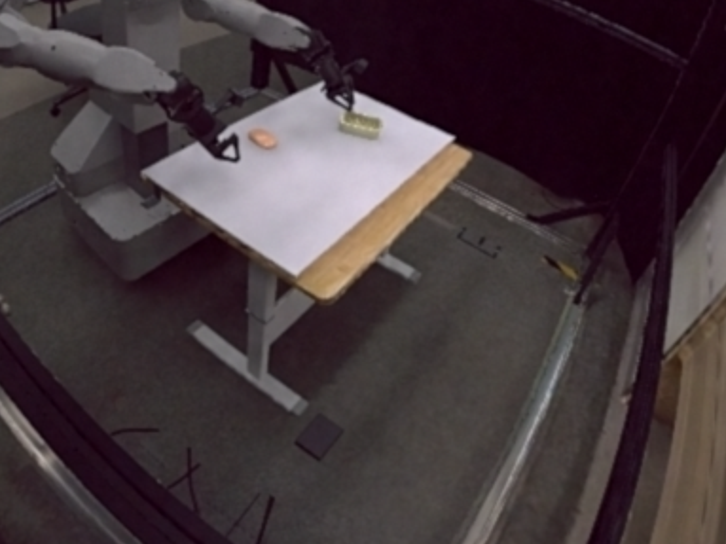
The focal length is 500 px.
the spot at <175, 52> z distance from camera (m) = 1.29
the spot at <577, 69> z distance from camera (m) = 2.13
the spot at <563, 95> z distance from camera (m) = 2.25
